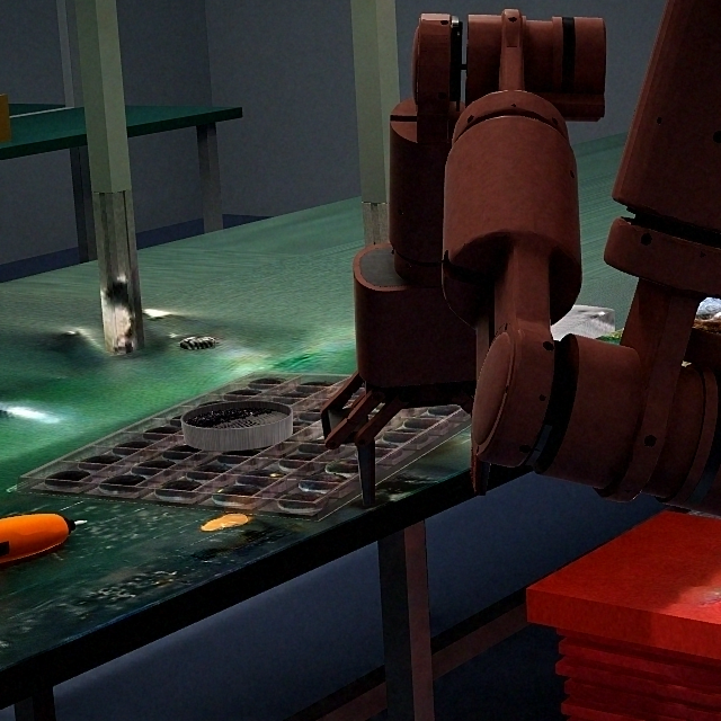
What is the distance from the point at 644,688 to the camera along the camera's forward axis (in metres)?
2.20

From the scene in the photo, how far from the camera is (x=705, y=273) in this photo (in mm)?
851

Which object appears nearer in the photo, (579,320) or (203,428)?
(203,428)

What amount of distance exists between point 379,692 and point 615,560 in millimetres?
506

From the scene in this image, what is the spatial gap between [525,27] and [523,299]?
0.22 meters

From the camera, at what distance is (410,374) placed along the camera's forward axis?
1.20 m

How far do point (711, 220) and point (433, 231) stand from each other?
29.6 centimetres

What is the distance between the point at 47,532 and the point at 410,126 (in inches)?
27.42

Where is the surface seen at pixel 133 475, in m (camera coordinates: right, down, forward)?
(-0.213, 0.108, 1.843)

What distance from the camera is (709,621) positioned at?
2.11 metres

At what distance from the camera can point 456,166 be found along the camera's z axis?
0.98 meters

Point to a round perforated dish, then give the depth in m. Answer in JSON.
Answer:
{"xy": [220, 435], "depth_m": 1.883}

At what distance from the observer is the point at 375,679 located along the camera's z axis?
271.8 centimetres

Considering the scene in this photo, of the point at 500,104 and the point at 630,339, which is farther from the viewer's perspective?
the point at 500,104

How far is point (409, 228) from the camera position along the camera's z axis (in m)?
1.12

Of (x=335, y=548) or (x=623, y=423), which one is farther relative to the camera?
(x=335, y=548)

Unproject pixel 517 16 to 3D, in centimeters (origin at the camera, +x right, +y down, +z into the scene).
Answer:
(8.4, -18.4, 104.9)

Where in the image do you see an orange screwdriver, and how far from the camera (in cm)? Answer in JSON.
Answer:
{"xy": [42, 532], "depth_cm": 165.4}

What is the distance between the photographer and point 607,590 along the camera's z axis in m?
2.23
